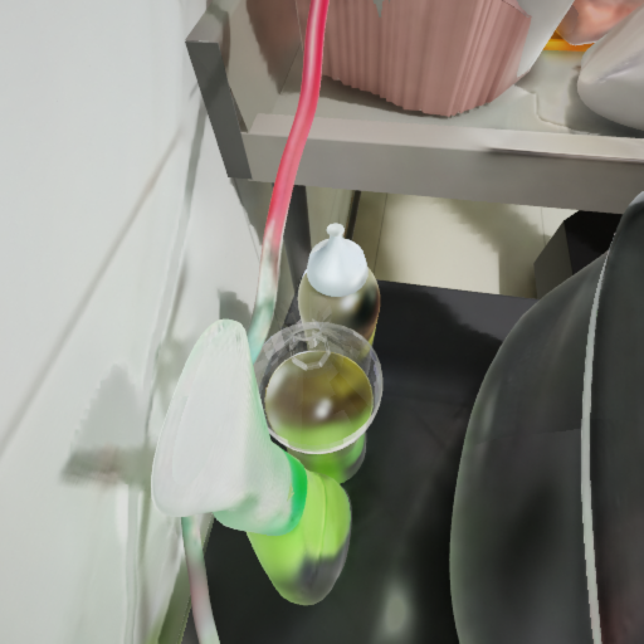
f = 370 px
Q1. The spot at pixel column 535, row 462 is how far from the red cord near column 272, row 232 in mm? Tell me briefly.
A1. Close to 176 mm.

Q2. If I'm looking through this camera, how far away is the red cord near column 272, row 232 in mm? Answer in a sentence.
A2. The camera is 164 mm from the red cord near column 272, row 232.

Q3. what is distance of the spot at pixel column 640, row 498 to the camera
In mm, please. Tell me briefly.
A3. Somewhere near 143 mm.

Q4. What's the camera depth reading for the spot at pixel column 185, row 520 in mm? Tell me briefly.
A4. 187 mm, roughly.

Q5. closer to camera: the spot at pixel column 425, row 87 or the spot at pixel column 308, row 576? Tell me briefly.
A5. Closer: the spot at pixel column 308, row 576

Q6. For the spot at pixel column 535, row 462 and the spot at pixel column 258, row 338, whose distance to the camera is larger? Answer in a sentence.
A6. My answer is the spot at pixel column 535, row 462.

